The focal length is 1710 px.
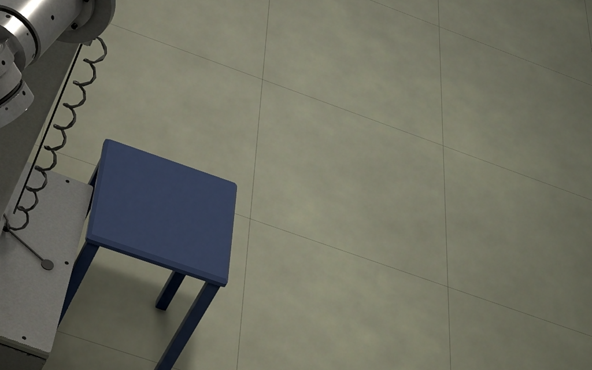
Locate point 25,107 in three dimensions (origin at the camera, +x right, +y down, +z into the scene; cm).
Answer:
(-42.6, -12.2, 268.8)

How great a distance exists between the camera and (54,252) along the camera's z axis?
3.66 m

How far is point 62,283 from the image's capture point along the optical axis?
11.842 feet

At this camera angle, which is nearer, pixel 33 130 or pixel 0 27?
pixel 0 27

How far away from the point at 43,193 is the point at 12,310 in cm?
35.6

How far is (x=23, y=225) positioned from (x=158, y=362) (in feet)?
1.91

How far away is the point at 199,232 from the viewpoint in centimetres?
382.7

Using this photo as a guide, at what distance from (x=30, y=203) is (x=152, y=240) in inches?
10.90

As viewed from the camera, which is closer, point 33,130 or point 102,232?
point 33,130

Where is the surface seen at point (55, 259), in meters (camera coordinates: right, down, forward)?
(-0.514, 0.159, 3.649)

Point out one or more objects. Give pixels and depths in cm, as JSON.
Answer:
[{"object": "blue stool", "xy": [179, 205], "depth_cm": 386.0}]

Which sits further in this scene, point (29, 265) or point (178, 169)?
point (178, 169)

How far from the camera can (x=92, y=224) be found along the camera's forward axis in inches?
145.94

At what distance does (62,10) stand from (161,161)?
118.0cm

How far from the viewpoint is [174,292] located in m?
4.21

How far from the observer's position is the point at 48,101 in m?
3.26

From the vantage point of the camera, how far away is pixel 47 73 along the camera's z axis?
126.61 inches

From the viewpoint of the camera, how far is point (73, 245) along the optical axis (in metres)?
3.70
